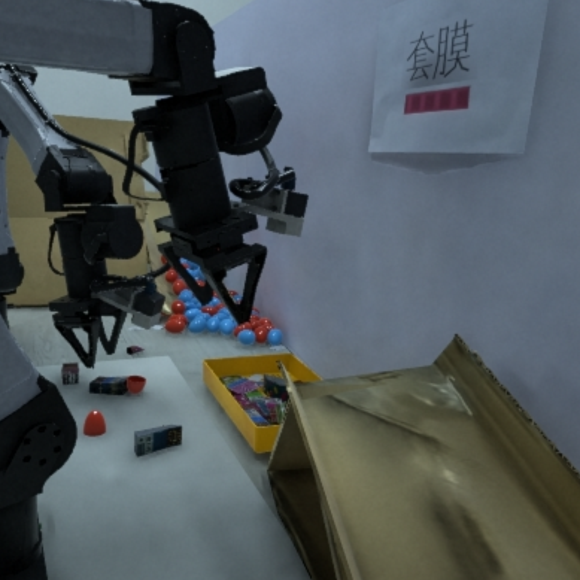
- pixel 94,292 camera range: 34 inches
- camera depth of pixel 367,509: 18 inches
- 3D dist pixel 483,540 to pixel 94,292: 24 inches
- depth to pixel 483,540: 17 inches
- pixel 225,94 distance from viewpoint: 22 inches
